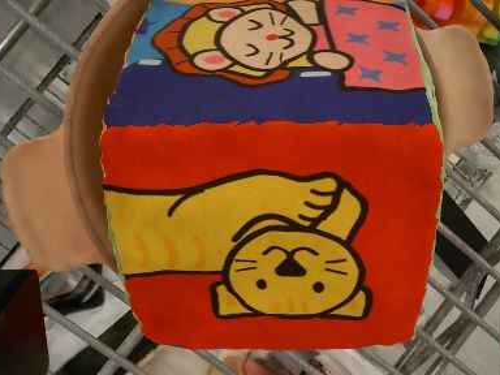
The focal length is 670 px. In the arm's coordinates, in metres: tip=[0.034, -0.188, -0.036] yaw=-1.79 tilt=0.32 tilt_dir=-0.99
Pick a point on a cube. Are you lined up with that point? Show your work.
Cube: pixel (276, 115)
Going straight down, the gripper lands at: (247, 251)
Gap right in the image ≈ 0.004 m
Gap up in the image ≈ 0.035 m
Image right, in the arm's axes = (cos(yaw), sin(yaw)) = (cos(-1.79), sin(-1.79)) = (-0.217, -0.976)
Image up, in the arm's axes = (-sin(yaw), cos(yaw)) = (0.976, -0.217)
Move = gap right × image right + gap up × image up = 0.004 × (-0.217, -0.976) + 0.035 × (0.976, -0.217) = (0.033, -0.011) m
Goal = tip + move = (0.034, -0.188) + (0.033, -0.011) = (0.067, -0.199) m
Distance to move = √(0.033² + (-0.011)²) = 0.035 m
Lined up (within 0.02 m)? 0.035 ≥ 0.02, so no
